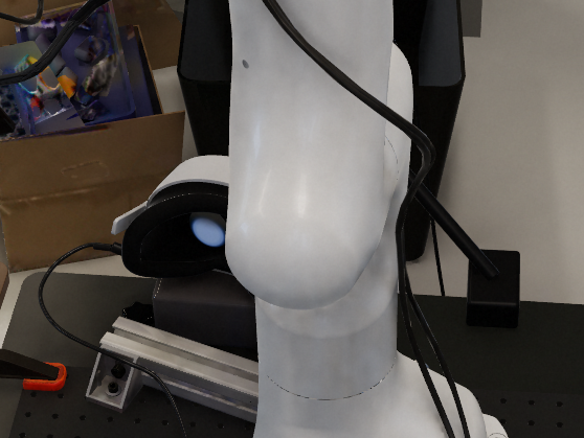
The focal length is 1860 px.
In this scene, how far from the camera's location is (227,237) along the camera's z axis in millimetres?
1270

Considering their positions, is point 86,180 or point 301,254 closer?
point 301,254

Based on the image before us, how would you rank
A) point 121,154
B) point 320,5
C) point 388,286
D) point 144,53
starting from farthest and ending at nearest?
point 144,53 > point 121,154 > point 388,286 > point 320,5

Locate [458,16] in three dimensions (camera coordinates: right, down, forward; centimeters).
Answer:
(25.1, -30.5, 279.9)

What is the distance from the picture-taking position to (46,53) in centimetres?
122.0

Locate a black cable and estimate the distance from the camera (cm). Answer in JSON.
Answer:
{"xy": [165, 390], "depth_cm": 163.4}

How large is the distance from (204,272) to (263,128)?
508mm

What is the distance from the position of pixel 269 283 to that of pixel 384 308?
16.7 centimetres

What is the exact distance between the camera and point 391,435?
4.807 ft

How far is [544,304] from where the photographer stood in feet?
5.943

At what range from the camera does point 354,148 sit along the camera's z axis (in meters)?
1.251

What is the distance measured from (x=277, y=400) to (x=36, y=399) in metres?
0.340

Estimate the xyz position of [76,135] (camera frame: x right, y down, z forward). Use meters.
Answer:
(-0.319, -0.124, 2.758)

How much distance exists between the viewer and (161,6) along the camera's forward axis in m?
3.200

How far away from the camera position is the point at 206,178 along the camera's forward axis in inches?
67.36

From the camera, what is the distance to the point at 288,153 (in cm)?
124.5

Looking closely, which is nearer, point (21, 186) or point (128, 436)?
point (128, 436)

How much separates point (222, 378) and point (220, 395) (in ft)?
0.091
